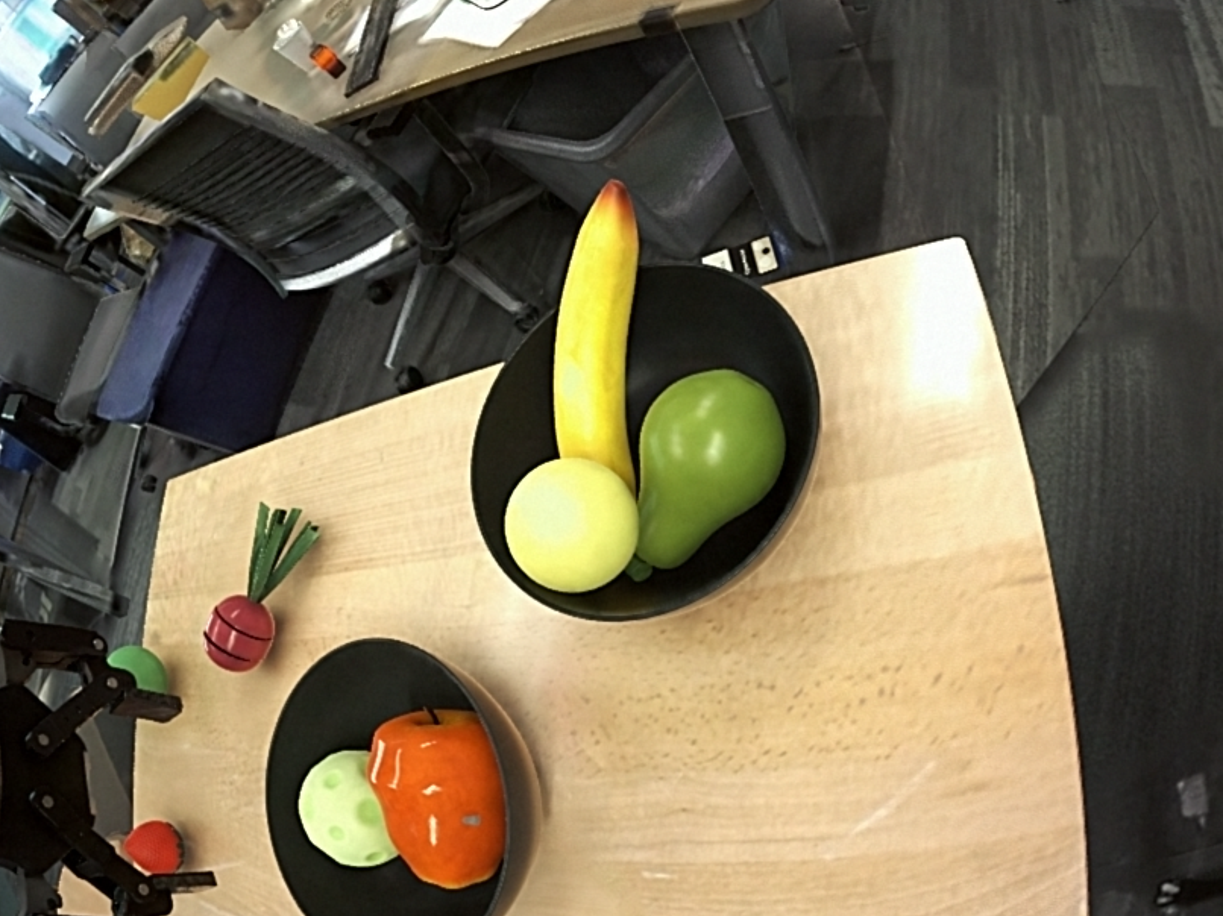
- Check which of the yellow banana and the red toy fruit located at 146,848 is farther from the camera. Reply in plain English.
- I'd go with the red toy fruit.
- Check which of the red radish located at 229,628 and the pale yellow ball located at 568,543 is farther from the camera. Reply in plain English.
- I'd go with the red radish.
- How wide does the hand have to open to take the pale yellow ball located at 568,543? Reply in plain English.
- It's about 0.058 metres across.
